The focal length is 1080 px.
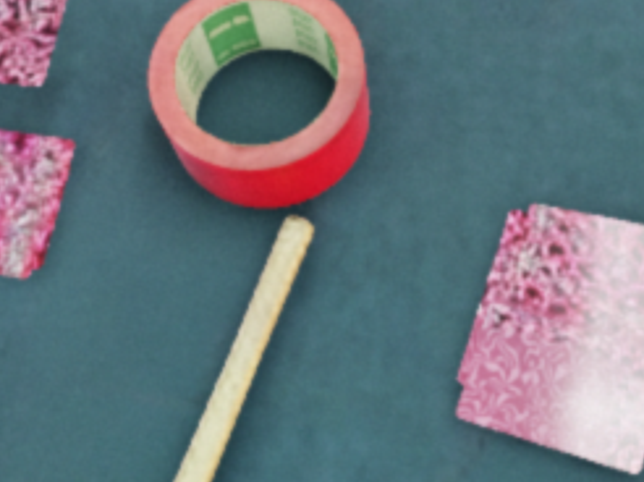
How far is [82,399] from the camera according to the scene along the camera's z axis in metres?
0.512

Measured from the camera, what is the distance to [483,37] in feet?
1.819

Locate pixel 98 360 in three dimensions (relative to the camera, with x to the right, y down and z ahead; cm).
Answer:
(-10.4, 5.6, 51.8)

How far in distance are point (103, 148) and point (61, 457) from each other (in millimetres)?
153

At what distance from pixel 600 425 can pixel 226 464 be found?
0.558 ft

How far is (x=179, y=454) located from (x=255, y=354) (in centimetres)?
5.7

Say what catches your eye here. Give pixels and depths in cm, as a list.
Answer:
- red tape roll (323, 150): 49.3 cm
- wooden drumstick (255, 320): 50.0 cm

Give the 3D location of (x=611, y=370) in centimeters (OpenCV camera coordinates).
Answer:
(13.2, 5.9, 48.7)

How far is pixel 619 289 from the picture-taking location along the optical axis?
0.501 m

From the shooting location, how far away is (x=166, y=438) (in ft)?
1.649

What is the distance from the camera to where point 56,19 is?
1.611 feet

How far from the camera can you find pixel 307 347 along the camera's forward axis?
510 millimetres

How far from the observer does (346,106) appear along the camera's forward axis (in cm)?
49.4

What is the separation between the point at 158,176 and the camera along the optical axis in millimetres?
546

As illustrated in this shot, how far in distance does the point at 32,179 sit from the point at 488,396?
24.8 cm
